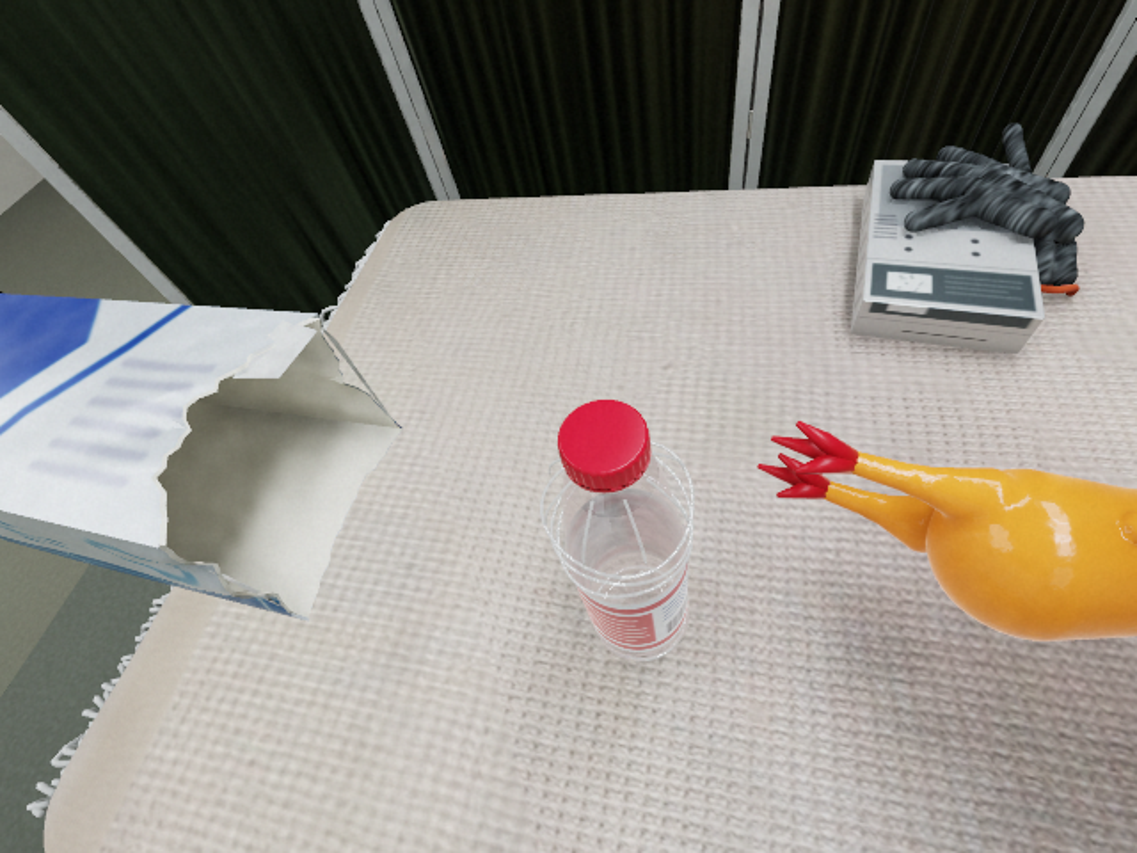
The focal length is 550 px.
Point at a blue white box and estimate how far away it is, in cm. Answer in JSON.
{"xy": [192, 457], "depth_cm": 16.0}
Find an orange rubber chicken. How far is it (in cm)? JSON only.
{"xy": [1009, 580], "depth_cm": 22.3}
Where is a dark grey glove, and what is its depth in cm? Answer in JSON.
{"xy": [979, 180], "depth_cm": 47.1}
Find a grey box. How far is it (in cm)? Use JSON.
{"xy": [1001, 299], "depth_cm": 42.5}
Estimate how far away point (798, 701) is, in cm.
33.1
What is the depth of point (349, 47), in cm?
90.6
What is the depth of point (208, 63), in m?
0.81
